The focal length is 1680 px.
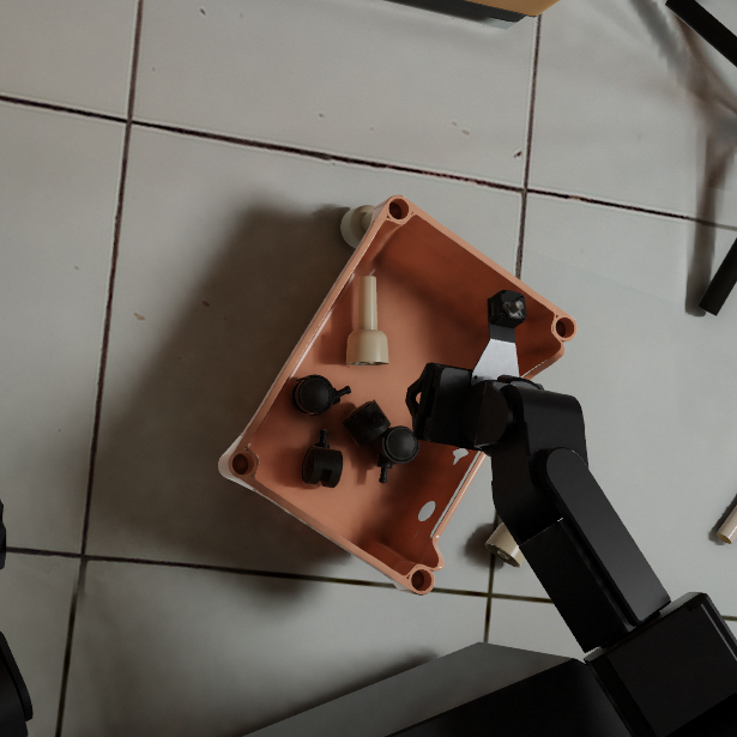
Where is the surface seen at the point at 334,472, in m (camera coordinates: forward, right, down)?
(1.579, -0.032, 0.098)

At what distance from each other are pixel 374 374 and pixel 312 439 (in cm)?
9.0

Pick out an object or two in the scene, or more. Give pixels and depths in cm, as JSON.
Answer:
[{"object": "black caster", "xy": [392, 439], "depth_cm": 160.2}]

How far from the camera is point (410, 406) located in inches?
59.28

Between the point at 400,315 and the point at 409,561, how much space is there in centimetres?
24.8

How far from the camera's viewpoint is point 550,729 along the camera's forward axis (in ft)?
4.565

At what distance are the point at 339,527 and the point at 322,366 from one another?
0.156 m

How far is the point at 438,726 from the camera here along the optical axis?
4.461 feet

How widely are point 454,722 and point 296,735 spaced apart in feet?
0.532

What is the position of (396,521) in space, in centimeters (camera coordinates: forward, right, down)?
(162.8, 2.7, 14.9)

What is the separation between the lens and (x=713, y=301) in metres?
1.739

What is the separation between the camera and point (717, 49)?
1731 millimetres

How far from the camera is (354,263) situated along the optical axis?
1.515 metres

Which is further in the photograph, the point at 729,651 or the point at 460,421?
the point at 460,421

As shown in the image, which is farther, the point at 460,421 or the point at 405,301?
the point at 405,301

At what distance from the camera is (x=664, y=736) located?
4.192ft

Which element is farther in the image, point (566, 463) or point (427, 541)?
point (427, 541)

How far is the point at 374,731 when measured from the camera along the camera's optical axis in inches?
54.13
